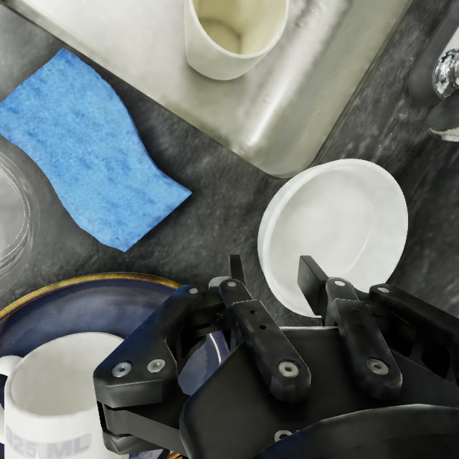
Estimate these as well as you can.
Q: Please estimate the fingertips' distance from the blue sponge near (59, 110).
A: 17 cm
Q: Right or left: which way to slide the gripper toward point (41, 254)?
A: left
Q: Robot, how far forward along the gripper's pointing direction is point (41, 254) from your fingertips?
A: 3 cm
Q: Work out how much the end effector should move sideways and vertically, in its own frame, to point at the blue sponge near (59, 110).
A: 13 cm left; 10 cm up
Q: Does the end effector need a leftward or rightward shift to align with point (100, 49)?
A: left
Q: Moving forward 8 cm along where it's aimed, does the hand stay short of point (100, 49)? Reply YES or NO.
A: YES
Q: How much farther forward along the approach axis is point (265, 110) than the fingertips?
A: 23 cm
